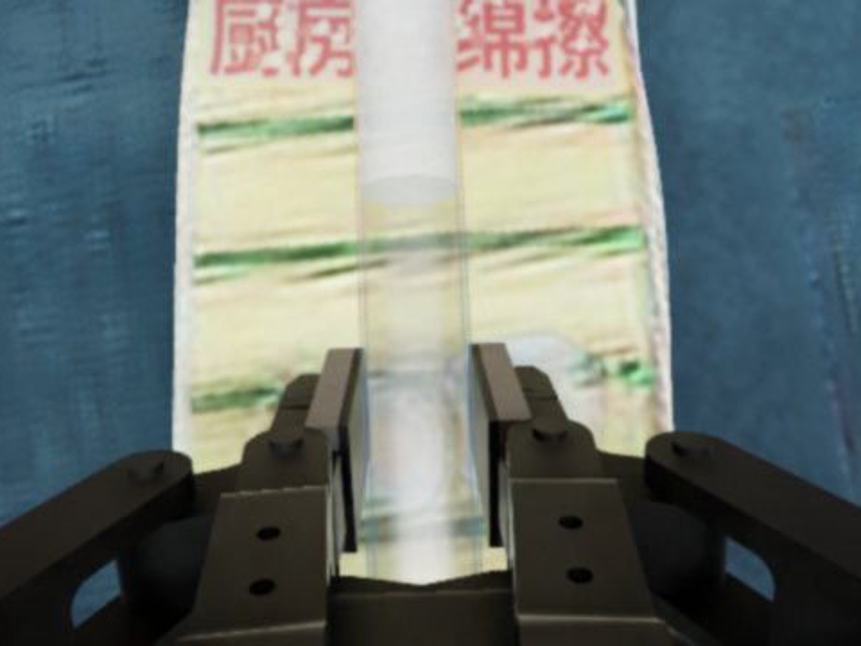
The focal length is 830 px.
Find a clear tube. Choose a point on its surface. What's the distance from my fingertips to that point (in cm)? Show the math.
Where the fingertips would meet: at (418, 407), depth ≈ 15.5 cm
Clear tube: at (399, 83), depth ≈ 14.7 cm
Ahead = object depth - fingertip depth = 14.7 - 15.5 = -0.8 cm
Right of the fingertips ≈ -0.3 cm
Down from the fingertips ≈ -5.8 cm
Total distance = √(ahead² + right² + down²) = √((-0.8)² + (-0.3)² + (-5.8)²) = 5.9 cm
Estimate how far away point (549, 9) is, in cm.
19.1
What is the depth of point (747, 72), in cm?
26.4
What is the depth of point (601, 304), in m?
0.179
